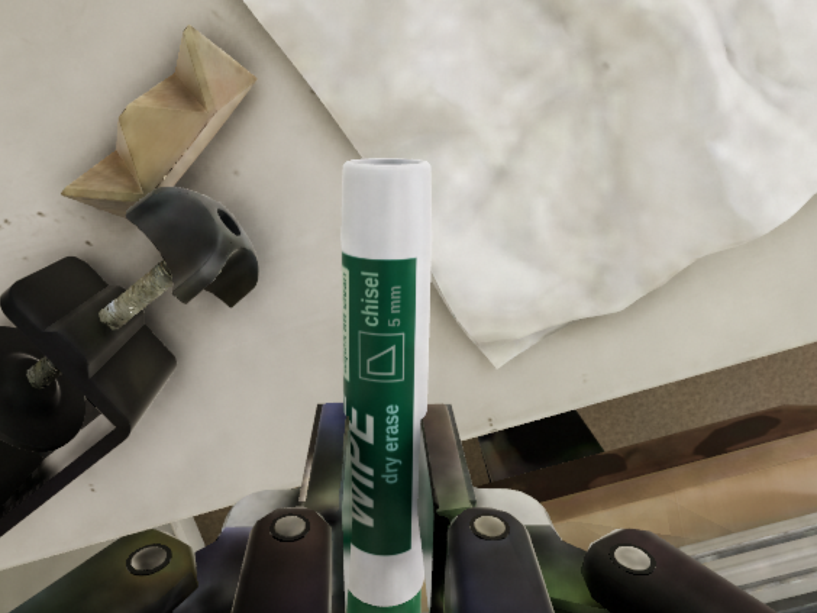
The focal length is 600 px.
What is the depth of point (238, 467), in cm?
22.9
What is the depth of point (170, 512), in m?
0.23
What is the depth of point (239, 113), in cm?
19.9
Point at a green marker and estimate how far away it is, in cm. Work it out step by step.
Position in the image: (378, 329)
Opposite edges: (343, 382), (426, 382)
Size in the image = 426 - 343 = 83 px
Real size ≈ 1.7 cm
Distance = focal length × real size / size in the image = 600 × 1.7 / 83 = 12.3 cm
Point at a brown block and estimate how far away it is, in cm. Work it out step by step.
Position in the image: (173, 123)
Opposite edges: (103, 209), (223, 50)
Size in the image = √((223 - 103)² + (209 - 50)²) = 199 px
Real size ≈ 6.2 cm
Distance = focal length × real size / size in the image = 600 × 6.2 / 199 = 18.7 cm
